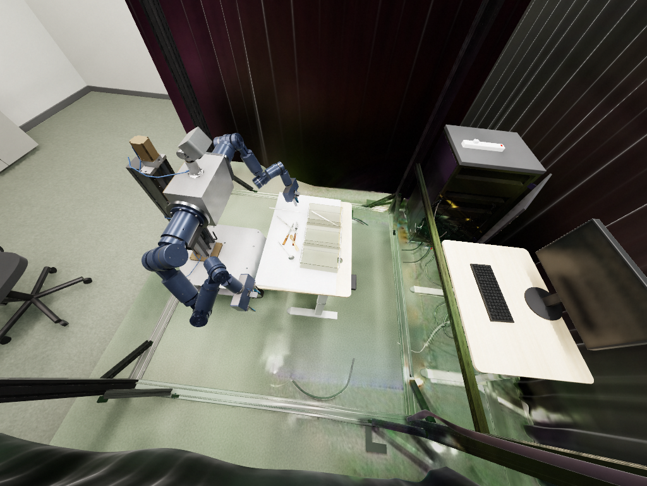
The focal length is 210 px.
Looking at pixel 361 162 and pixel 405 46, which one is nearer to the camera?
pixel 405 46

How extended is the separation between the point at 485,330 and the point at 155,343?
2199mm

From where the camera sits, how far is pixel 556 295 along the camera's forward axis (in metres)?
1.178

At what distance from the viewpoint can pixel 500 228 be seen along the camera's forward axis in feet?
4.730

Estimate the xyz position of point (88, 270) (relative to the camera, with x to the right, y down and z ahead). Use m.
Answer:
(-2.090, 0.244, 1.900)

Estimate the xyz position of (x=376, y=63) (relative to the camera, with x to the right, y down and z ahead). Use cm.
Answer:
(42.3, -143.4, 171.4)

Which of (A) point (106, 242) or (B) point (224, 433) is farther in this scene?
(A) point (106, 242)

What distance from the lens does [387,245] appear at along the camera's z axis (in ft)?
7.692

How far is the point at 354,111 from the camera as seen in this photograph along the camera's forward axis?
1969 millimetres

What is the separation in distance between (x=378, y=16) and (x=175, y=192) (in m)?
1.795

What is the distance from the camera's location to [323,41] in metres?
1.610

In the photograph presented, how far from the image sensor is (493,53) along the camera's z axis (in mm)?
1551

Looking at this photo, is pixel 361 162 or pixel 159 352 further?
pixel 361 162

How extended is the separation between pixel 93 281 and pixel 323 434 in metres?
2.238

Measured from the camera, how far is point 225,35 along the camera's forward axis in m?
1.880

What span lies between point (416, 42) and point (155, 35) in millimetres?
1788

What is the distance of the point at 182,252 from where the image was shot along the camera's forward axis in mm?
851
